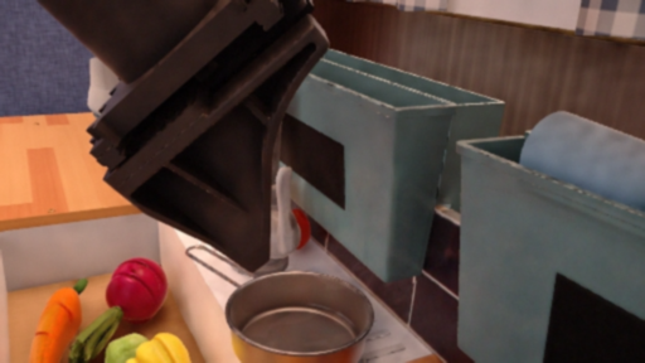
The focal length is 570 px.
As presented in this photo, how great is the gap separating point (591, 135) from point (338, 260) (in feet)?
0.974

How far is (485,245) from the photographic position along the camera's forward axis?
0.272m

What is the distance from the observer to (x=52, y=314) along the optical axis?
48.1cm

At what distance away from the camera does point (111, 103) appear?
220 millimetres

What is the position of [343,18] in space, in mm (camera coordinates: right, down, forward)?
(26, -205, 721)

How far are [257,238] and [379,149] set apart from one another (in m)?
0.111

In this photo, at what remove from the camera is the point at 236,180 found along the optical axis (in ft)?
0.803

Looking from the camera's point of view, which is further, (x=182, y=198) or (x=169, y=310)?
(x=169, y=310)

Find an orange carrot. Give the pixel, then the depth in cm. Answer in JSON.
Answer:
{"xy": [48, 345], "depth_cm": 45.3}

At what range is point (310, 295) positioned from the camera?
1.368 feet

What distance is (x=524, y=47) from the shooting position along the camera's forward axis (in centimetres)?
47.0

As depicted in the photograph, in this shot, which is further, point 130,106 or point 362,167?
point 362,167

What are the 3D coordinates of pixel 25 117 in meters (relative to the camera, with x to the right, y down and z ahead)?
(-0.446, -0.096, 0.860)

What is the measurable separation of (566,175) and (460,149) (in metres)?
0.056

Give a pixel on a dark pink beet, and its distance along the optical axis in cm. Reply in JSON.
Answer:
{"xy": [124, 300], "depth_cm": 50.5}

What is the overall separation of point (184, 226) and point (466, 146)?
0.436 feet

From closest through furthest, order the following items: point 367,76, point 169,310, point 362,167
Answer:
point 362,167
point 367,76
point 169,310

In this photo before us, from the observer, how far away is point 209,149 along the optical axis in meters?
0.235

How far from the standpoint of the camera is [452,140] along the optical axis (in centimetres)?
34.7

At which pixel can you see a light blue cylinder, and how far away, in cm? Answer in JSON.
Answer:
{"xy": [552, 154], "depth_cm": 23.1}
